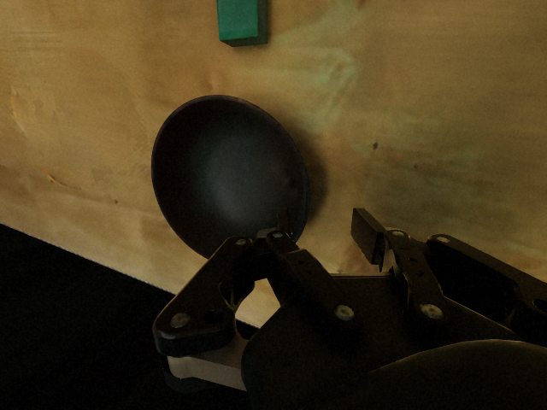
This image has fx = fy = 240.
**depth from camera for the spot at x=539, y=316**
71 millimeters.

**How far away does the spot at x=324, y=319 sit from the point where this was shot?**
69 millimeters.

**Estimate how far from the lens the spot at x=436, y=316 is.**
67 millimeters.

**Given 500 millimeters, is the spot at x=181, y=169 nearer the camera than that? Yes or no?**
Yes.

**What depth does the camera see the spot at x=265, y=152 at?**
262 millimeters.

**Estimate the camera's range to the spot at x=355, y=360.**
60 millimeters.

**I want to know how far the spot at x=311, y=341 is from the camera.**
67 millimeters.

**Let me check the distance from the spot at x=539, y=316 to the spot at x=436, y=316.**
34 millimeters.

